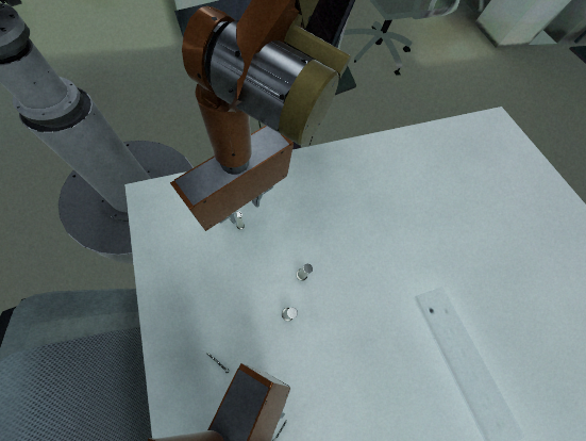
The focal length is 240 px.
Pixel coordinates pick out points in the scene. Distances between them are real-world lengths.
<question>what is distance between point (551, 363) and point (500, 399)</question>
<answer>16.0 centimetres.</answer>
<question>please estimate depth for point (24, 353)</question>
<answer>29.5 centimetres.</answer>
<question>What's the z-distance of point (517, 146) from the camera?</question>
<answer>81.3 centimetres.</answer>
<question>Find the real distance, not the image one, between point (517, 146) and point (33, 436).</question>
<answer>128.5 centimetres.</answer>
<question>Say the depth of point (500, 399).</question>
<answer>48.4 centimetres.</answer>
